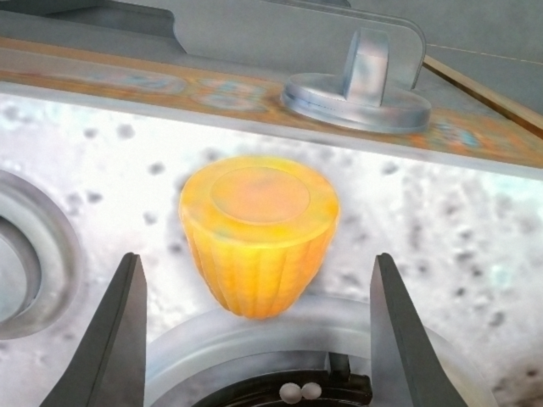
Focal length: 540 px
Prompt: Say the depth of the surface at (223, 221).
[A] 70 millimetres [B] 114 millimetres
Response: [B] 114 millimetres

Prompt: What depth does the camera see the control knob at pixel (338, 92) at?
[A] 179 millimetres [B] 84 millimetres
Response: [A] 179 millimetres

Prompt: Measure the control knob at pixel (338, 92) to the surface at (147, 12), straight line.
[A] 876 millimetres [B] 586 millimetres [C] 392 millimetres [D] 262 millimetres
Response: [C] 392 millimetres

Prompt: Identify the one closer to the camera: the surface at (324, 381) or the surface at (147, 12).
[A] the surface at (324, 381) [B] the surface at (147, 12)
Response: [A] the surface at (324, 381)

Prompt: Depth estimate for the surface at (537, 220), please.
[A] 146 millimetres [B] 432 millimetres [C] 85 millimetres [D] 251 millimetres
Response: [A] 146 millimetres

